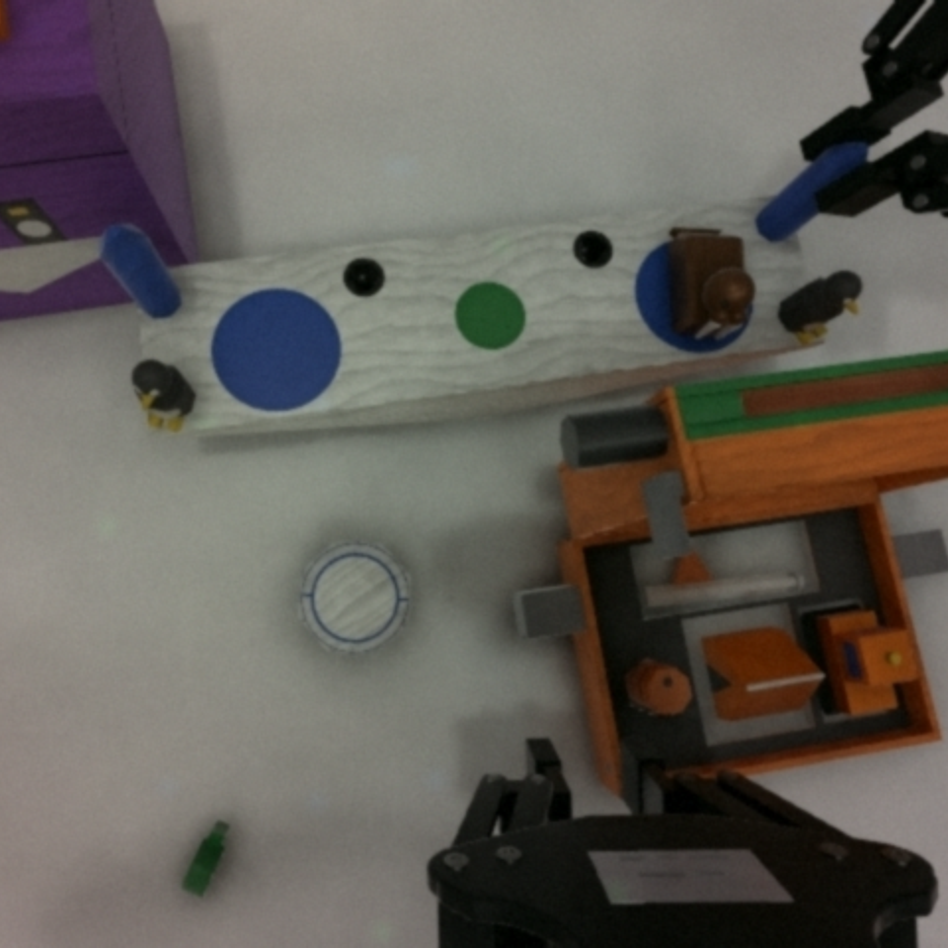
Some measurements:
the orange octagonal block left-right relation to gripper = right
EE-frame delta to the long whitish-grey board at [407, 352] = 5.1 cm to the left, then 12.3 cm up, then 2.8 cm forward
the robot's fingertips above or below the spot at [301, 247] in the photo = below
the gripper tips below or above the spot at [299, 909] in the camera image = above
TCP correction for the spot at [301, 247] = 9.4 cm to the left, then 17.5 cm up
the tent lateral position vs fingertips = 6.9 cm to the right
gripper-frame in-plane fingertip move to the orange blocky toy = 10.1 cm to the right, then 2.6 cm up
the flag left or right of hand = right
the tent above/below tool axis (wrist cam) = 1.5 cm up
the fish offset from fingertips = 11.7 cm to the left, then 4.7 cm down, then 2.9 cm forward
